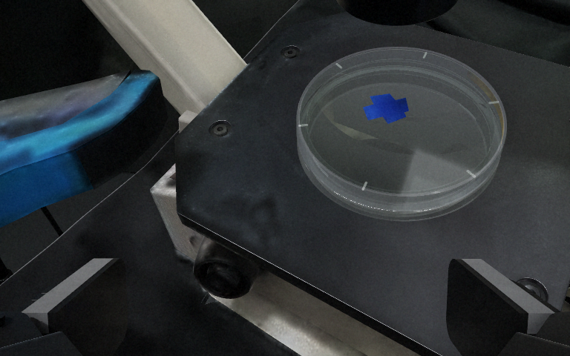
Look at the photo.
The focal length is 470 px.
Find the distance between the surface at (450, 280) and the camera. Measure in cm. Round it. 12 centimeters from the camera.
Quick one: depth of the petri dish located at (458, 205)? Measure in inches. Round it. 8 inches, roughly.
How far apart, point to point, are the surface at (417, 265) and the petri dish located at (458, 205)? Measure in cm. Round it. Straight line: 3 centimeters.
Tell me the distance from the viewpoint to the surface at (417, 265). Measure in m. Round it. About 0.19 meters.
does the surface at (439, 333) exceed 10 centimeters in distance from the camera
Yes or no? yes
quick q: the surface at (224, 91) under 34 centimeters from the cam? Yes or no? yes
